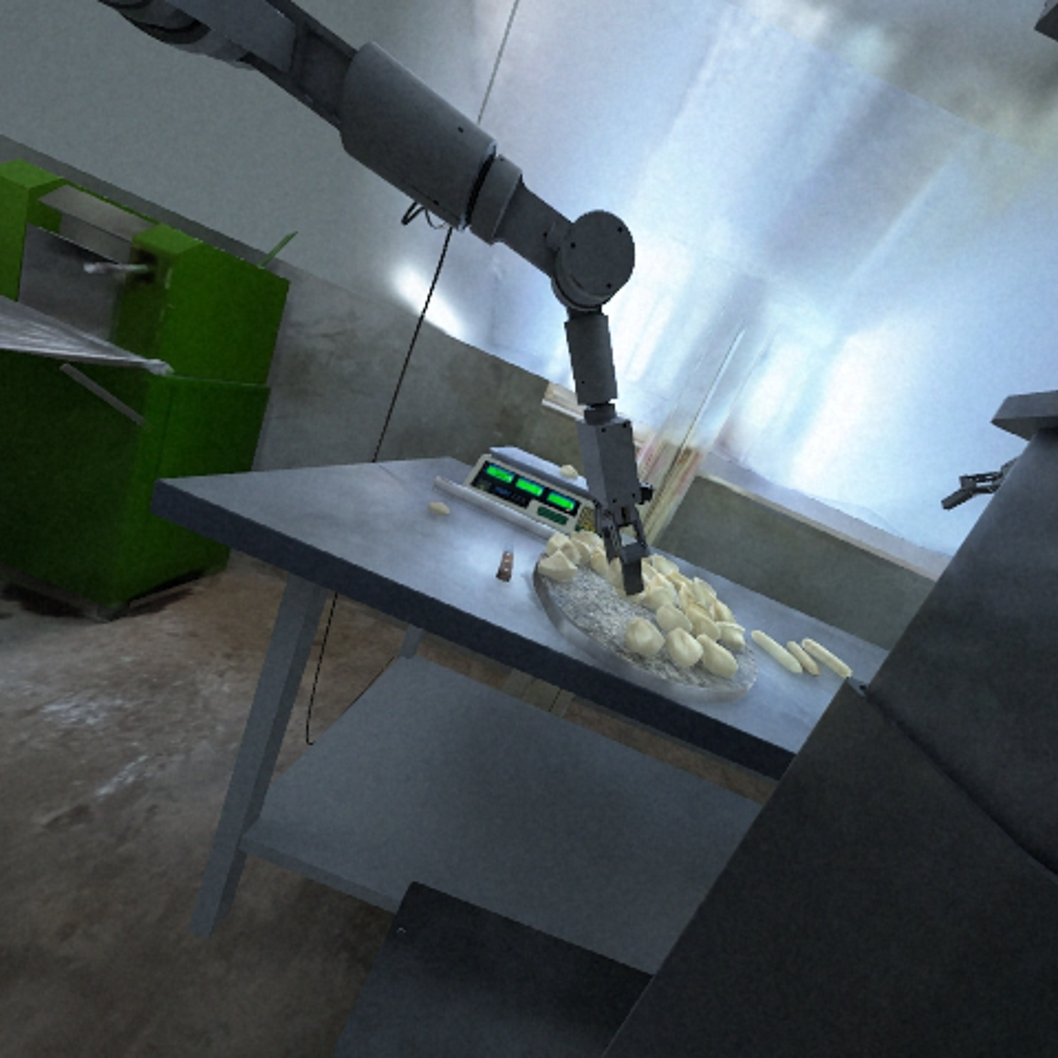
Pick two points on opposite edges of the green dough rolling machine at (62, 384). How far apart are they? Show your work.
Actual size: about 107.1 cm
Edge pixels: (17, 568), (109, 198)
Apparent size = sqrt((109 - 17)^2 + (568 - 198)^2) = 381 px
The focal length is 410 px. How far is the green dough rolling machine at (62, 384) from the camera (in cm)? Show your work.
Depth = focal length * actual size / apparent size = 410 * 107.1 / 381 = 115.3 cm
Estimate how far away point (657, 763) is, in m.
1.294
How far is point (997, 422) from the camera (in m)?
0.240
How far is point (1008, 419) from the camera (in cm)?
23.2
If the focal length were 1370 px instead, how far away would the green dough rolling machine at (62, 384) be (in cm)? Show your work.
Depth = focal length * actual size / apparent size = 1370 * 107.1 / 381 = 385.1 cm
